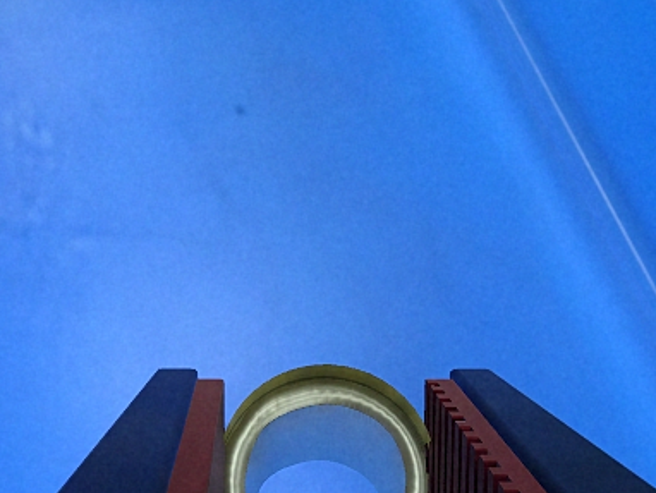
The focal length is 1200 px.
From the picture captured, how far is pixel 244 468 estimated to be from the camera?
13.0 cm

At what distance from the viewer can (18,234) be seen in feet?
0.70

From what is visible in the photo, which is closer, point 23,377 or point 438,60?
point 23,377

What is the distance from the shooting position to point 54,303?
208 millimetres

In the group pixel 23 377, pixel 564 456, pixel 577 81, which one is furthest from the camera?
pixel 577 81

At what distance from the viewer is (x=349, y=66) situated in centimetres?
23.2

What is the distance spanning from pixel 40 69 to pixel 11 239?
0.04m

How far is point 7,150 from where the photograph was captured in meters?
0.22

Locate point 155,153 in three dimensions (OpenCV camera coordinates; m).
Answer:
(-0.032, -0.017, 0.222)

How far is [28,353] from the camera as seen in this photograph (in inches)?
8.04

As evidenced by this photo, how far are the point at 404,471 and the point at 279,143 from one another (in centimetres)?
10.3

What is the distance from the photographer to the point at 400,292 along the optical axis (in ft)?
0.69

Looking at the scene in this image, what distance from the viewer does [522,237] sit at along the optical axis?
8.53 inches

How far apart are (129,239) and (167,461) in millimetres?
125

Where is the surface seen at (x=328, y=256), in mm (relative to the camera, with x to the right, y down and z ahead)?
(0, 2, 214)

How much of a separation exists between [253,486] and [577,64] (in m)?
0.12

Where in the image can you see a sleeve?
(313, 407)

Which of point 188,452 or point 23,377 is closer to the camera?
point 188,452
